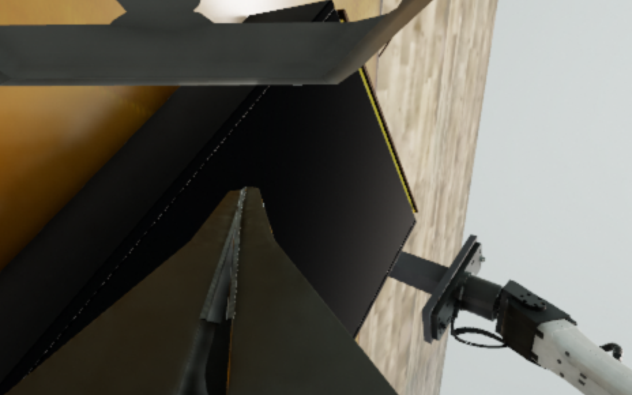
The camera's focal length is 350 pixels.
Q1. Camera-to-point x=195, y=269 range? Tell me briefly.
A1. Somewhere near 64 millimetres.

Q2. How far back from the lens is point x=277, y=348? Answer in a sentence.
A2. The depth is 48 millimetres.

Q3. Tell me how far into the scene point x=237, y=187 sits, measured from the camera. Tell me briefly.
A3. Maybe 159 millimetres.

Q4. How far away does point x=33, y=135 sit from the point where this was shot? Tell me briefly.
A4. 144 millimetres.

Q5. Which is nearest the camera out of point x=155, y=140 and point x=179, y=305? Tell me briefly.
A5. Going with point x=179, y=305.

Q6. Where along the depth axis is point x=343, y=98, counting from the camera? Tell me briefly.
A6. 206 millimetres, roughly.

